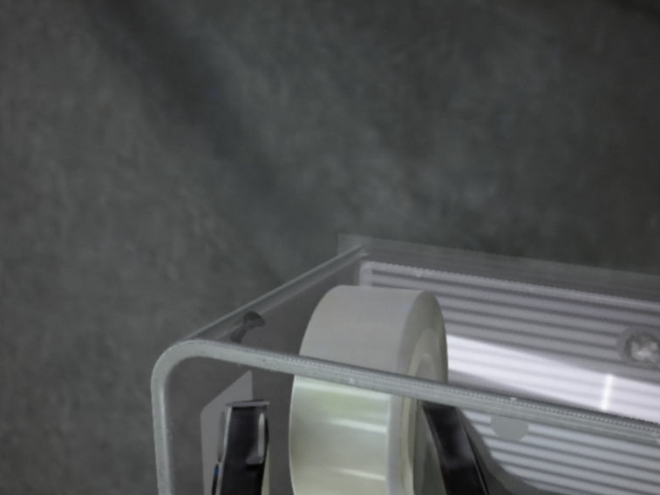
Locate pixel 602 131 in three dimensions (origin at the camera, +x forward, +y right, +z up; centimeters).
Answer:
(18.1, 5.7, 2.5)

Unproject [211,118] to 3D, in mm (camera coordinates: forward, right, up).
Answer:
(201, -28, 31)

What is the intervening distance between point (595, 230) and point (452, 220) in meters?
0.031

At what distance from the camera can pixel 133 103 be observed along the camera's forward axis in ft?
0.666

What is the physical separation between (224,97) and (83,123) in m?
0.039

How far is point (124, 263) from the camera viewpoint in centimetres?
22.1

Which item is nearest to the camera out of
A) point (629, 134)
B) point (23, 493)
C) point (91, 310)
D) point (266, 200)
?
point (629, 134)

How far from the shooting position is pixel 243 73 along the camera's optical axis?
0.646 ft

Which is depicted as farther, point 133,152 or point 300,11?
point 133,152

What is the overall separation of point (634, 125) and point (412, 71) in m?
0.048

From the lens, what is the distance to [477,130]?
7.30 inches

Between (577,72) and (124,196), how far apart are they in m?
0.113

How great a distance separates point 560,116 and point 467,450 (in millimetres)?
79

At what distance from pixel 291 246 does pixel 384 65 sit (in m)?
0.049

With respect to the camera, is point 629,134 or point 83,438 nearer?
point 629,134

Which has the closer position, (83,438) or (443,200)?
(443,200)

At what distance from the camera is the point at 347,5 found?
7.23 inches

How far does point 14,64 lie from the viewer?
0.690 feet

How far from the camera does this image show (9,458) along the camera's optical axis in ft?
0.834

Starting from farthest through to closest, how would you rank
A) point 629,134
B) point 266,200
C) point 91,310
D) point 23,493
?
point 23,493 → point 91,310 → point 266,200 → point 629,134

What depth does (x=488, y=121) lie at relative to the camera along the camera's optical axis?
184mm

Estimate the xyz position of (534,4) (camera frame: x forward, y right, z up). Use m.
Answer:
(0.174, 0.042, 0.050)

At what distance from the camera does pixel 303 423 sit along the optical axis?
0.159 m
